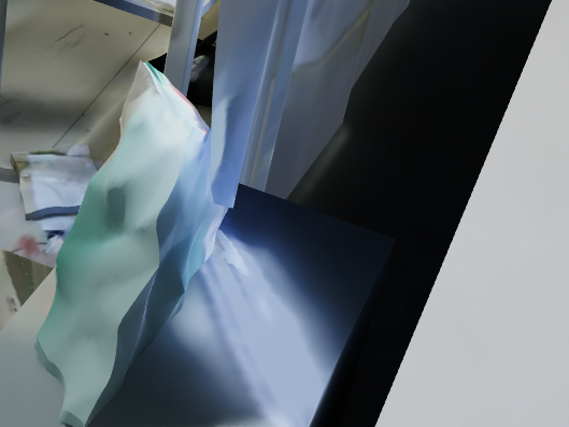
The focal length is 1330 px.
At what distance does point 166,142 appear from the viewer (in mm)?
1538

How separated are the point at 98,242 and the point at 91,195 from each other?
2.29 inches

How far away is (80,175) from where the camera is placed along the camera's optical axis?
8.656 feet

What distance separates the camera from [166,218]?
153.9 cm

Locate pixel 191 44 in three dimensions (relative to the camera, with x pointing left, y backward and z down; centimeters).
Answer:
(16.1, -231.9, -29.3)

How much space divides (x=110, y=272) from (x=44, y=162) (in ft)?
3.769

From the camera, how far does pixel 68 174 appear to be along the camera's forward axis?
2632 mm

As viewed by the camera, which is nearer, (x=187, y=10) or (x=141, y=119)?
(x=141, y=119)

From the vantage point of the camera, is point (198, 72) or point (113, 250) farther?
point (198, 72)

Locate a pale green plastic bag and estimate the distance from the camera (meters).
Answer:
(154, 212), 1.515 meters

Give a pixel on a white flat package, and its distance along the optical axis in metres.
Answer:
[40,189], 2.573 metres

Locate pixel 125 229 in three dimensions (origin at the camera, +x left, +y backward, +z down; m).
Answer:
(0.187, -1.559, 0.019)

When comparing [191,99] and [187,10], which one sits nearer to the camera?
[187,10]

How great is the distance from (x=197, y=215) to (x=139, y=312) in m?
0.165

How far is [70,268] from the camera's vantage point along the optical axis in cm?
157.9

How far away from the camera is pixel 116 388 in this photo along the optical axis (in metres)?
1.546

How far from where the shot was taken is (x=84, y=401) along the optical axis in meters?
1.496

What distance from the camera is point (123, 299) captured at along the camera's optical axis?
1.518 m

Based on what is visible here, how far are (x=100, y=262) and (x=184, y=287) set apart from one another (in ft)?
0.608
